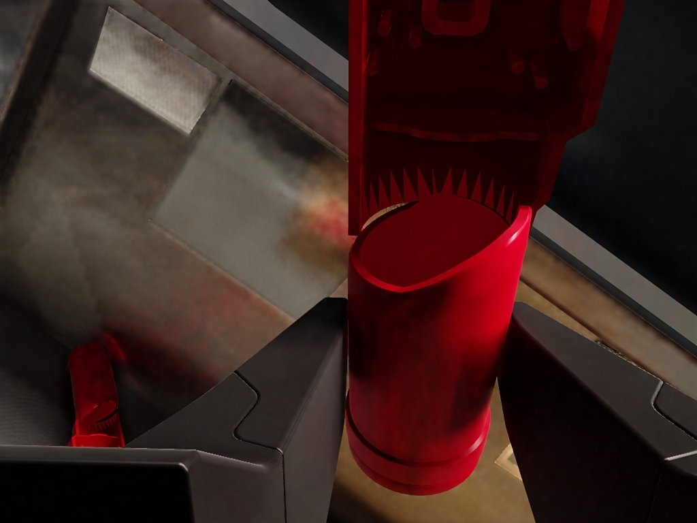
As for the red plastic molding at [479, 143] and point [39, 82], the farther away is point [39, 82].
The distance of point [122, 203] from the red plastic molding at [479, 143] is about thirty-four centimetres.
The distance between the lens and point [525, 521] is forty-two centimetres.
Point [603, 320] appears at a camera distance of thirty-five centimetres.
The straight-line distance between point [51, 444] and point [525, 521] is thirty centimetres.
Point [122, 203] sits forty centimetres from the camera.
The direct distance between point [212, 92] and point [472, 223] works out to twenty-nine centimetres.
Between point [472, 223] and point [212, 92], the lens is nearest to point [472, 223].
